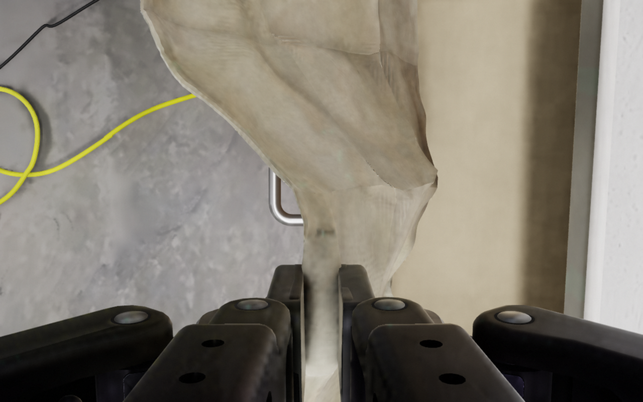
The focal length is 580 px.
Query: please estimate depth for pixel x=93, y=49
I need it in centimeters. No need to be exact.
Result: The estimated depth of pixel x=93, y=49 from the camera is 109 cm.
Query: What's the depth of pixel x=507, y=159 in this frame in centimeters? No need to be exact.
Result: In camera coordinates, pixel x=507, y=159 has a depth of 44 cm.
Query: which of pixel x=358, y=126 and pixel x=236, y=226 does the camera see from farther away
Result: Of pixel x=358, y=126 and pixel x=236, y=226, the one farther from the camera is pixel x=236, y=226.
